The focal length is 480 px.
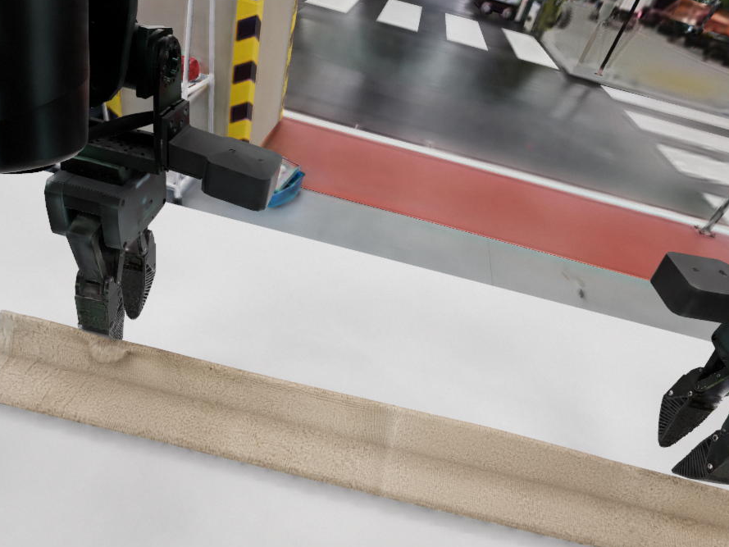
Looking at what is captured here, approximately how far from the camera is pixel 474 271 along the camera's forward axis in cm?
218.2

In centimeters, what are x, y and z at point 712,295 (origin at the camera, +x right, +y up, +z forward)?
(24.2, -1.5, 34.4)

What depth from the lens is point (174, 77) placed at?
1.029ft

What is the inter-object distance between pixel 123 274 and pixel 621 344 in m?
0.666

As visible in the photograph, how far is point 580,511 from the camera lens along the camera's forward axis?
0.471 m

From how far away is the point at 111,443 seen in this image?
0.433 metres

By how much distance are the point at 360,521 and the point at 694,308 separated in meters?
0.321

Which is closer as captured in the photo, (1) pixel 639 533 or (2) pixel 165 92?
(2) pixel 165 92

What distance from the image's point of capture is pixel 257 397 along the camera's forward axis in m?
0.458

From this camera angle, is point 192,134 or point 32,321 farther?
point 32,321

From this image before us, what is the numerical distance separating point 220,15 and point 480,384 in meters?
1.974

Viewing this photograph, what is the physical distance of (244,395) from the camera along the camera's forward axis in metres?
0.457

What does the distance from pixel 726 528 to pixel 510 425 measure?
0.706 ft

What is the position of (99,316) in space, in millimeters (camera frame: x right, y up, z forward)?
(-218, -35, 386)

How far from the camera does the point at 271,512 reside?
42.3 cm

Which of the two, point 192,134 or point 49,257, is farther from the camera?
point 49,257

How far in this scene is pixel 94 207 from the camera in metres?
0.330
